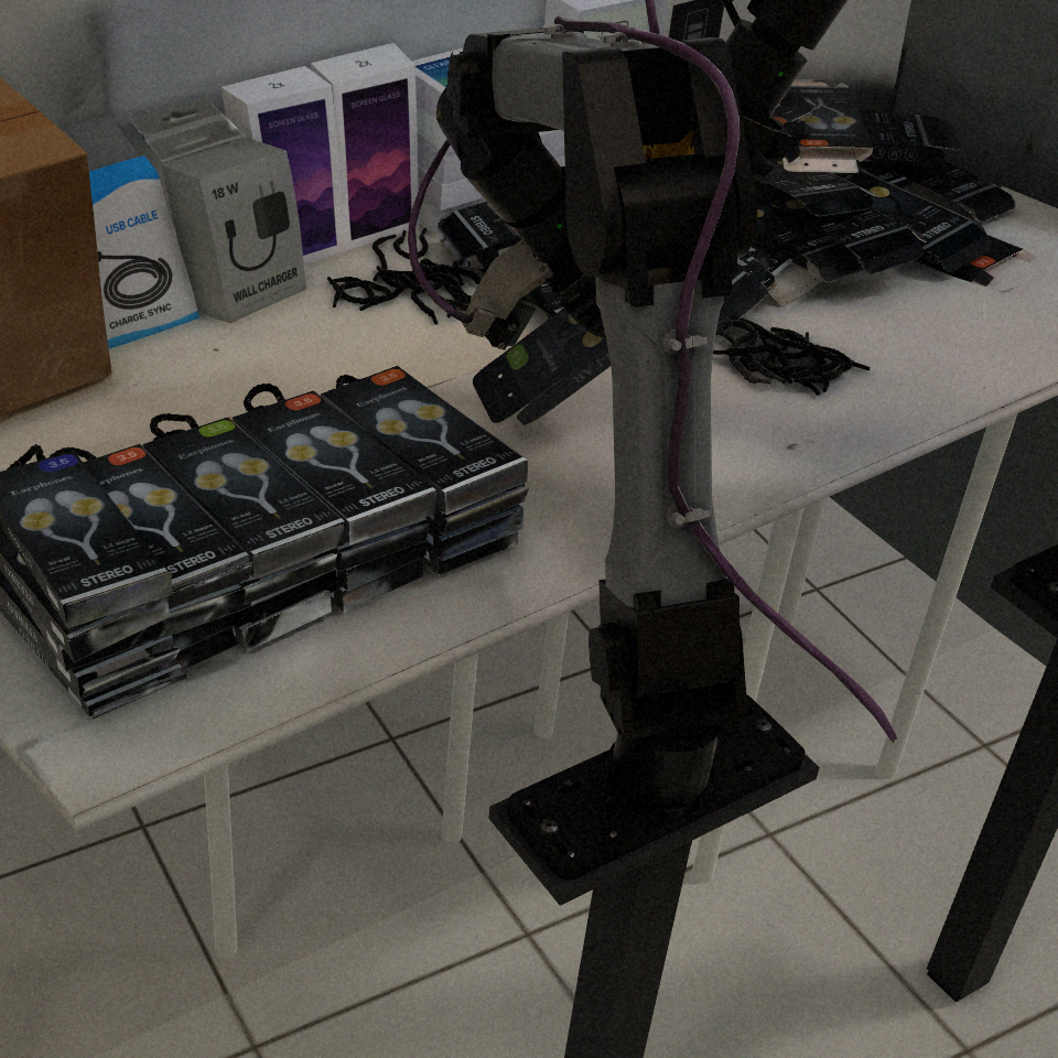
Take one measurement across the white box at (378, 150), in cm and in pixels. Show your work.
Actual size ≈ 17.9 cm
Edge pixels: (359, 50), (394, 234)
Size in the image = √((394 − 359)² + (234 − 50)²) = 187 px
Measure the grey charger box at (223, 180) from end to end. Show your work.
Actual size ≈ 19.9 cm
Edge pixels: (195, 100), (268, 306)
Size in the image = √((268 − 195)² + (306 − 100)²) = 219 px
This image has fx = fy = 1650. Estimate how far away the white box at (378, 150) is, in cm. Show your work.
Depth = focal length × actual size / size in the image = 1650 × 17.9 / 187 = 157.9 cm
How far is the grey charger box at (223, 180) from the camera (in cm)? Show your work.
Depth = focal length × actual size / size in the image = 1650 × 19.9 / 219 = 149.9 cm
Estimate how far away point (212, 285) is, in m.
1.501
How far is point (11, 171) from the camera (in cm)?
126.0
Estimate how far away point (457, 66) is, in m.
1.122
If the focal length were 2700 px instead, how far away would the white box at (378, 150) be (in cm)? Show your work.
Depth = focal length × actual size / size in the image = 2700 × 17.9 / 187 = 258.4 cm
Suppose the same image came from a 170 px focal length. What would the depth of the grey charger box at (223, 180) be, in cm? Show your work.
Depth = focal length × actual size / size in the image = 170 × 19.9 / 219 = 15.4 cm
